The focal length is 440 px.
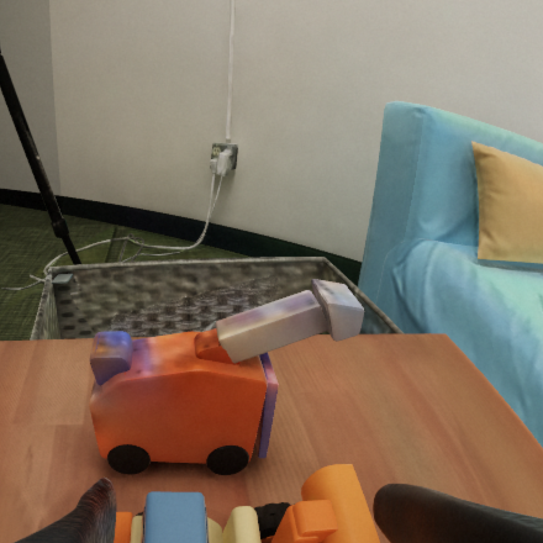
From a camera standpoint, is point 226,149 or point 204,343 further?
point 226,149

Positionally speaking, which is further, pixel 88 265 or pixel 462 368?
pixel 88 265

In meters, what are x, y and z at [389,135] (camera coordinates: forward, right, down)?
(0.872, 0.251, -0.279)

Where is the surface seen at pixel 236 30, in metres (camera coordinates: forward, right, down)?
(1.496, -0.067, -0.896)

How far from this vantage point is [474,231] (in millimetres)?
873

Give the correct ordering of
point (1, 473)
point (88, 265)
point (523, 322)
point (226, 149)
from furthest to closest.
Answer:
point (226, 149) > point (88, 265) > point (523, 322) > point (1, 473)

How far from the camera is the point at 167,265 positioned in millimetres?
737

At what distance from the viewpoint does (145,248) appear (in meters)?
1.749

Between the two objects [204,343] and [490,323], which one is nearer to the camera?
[204,343]

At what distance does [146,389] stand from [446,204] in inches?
31.03

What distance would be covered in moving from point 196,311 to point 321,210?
0.940 metres

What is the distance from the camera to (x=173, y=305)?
0.768 meters

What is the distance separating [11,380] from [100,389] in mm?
115

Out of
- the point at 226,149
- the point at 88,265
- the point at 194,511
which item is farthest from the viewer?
the point at 226,149

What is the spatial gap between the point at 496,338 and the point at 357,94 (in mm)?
1098

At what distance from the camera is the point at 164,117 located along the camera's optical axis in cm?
173.0

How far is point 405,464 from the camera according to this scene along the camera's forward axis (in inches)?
9.20

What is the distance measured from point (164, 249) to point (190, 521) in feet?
5.580

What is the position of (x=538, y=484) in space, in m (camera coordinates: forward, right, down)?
(0.232, 0.184, 0.119)

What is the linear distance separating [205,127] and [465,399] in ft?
5.160

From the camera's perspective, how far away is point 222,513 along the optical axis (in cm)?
18.3

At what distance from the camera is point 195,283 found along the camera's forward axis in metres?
0.768

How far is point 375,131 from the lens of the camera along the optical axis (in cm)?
145.3
